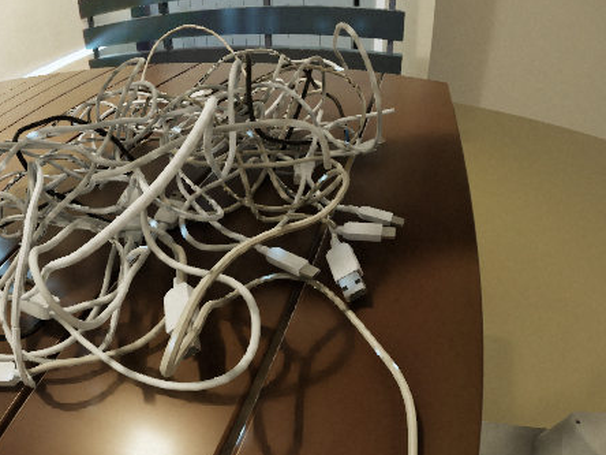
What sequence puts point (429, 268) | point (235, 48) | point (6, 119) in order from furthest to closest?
point (235, 48), point (6, 119), point (429, 268)

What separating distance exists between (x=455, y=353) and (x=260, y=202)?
5.02 inches

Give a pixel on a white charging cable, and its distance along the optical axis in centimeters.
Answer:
[337,263], 15.0 centimeters

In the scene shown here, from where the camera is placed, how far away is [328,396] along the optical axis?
11.4 cm

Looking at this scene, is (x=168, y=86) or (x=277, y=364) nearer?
(x=277, y=364)

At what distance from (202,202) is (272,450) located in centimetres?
14.0

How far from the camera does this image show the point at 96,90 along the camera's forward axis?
395mm

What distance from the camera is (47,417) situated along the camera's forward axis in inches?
3.82

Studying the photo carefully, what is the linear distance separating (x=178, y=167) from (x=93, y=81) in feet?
1.64

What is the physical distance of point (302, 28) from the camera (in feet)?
3.48

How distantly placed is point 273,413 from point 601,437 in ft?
1.92

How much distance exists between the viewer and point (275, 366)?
4.83 inches

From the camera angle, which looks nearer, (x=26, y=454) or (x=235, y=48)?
(x=26, y=454)

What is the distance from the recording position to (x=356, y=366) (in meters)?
0.12

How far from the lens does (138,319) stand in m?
0.14

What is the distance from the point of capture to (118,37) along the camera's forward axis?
1210mm

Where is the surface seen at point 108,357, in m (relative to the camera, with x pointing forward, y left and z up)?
(0.113, 0.071, -0.049)

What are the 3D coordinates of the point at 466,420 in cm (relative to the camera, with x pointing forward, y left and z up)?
(10.3, -5.7, -6.7)
